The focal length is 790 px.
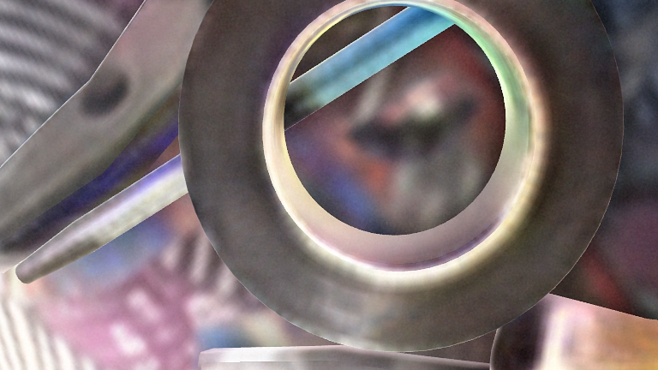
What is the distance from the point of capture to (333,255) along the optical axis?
0.113 metres

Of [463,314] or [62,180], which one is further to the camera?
[62,180]

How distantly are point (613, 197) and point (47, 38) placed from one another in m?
0.112

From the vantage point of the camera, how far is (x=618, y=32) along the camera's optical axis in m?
0.133

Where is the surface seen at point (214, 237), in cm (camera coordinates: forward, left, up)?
(11.3, 1.6, -0.7)

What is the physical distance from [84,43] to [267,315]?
0.066m

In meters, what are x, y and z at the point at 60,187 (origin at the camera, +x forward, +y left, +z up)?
(0.139, 0.047, 0.000)

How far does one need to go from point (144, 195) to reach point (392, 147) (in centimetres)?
4.3

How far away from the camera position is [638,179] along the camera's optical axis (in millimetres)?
129

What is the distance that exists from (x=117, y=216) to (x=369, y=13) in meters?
0.058

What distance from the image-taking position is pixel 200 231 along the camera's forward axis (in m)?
0.146

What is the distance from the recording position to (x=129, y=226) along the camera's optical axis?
5.25 inches

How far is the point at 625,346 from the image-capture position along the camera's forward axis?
4.25 inches

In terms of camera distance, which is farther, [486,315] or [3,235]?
[3,235]

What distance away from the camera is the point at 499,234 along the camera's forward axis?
0.111m

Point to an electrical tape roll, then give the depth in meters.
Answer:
(230, 119), 0.110 meters

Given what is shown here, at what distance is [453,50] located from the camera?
0.137 m
